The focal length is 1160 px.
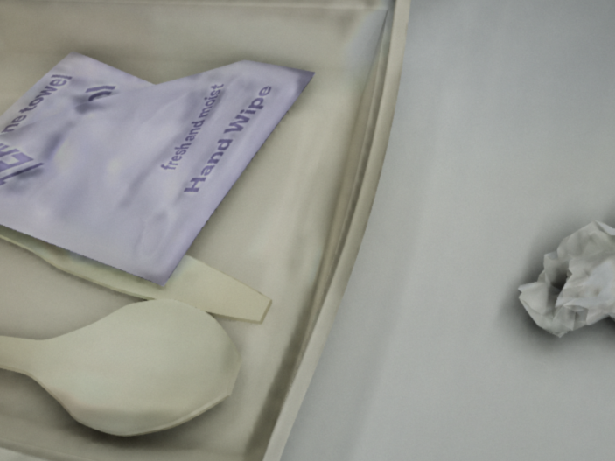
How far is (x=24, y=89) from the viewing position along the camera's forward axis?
0.349 m

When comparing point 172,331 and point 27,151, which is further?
point 27,151

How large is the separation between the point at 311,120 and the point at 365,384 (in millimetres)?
75

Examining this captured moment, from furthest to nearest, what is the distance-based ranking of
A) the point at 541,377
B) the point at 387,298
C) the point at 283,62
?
the point at 283,62 → the point at 387,298 → the point at 541,377

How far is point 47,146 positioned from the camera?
324 millimetres

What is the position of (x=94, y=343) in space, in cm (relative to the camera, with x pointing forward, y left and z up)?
(29.5, 5.4, -2.9)

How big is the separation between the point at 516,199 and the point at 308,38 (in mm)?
71

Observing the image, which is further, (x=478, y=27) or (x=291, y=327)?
(x=478, y=27)

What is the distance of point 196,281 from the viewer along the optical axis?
0.296 m

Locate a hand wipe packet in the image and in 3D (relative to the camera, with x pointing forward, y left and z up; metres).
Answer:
(127, 185), at (0.309, 0.048, 0.012)

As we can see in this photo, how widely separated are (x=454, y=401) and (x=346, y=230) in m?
0.047

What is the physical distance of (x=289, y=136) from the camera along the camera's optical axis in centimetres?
30.9

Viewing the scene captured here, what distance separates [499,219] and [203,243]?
77 mm

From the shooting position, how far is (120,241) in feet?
0.994

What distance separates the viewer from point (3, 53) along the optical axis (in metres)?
0.355

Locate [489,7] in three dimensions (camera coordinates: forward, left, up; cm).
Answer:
(32.3, -5.1, 6.3)

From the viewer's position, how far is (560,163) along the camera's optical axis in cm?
29.3

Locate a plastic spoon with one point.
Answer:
[153, 364]

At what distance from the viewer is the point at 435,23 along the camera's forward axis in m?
0.326
